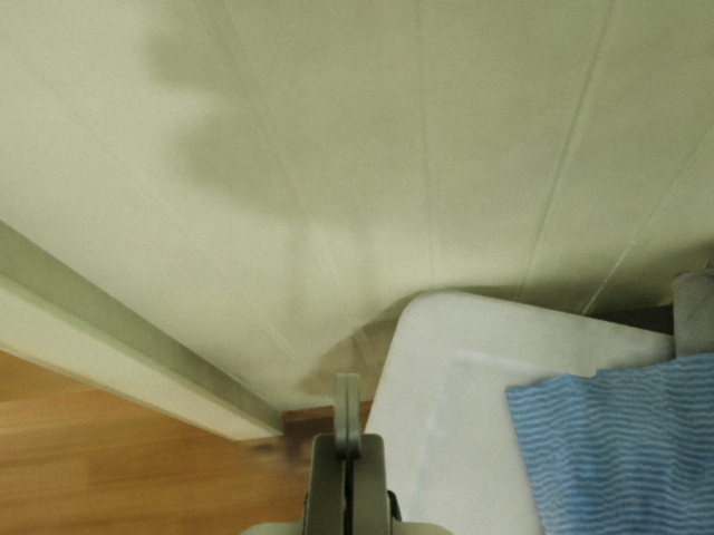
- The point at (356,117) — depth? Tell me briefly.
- The estimated depth of the point at (356,117) from the camera is 0.395 m.
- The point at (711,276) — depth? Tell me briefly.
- The estimated depth of the point at (711,276) from the camera is 0.633 m.
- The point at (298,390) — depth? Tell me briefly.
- The estimated depth of the point at (298,390) from the camera is 1.090 m.
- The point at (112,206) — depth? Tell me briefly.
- The estimated depth of the point at (112,206) from the camera is 0.463 m.
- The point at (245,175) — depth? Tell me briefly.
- The estimated depth of the point at (245,175) from the camera is 0.443 m.
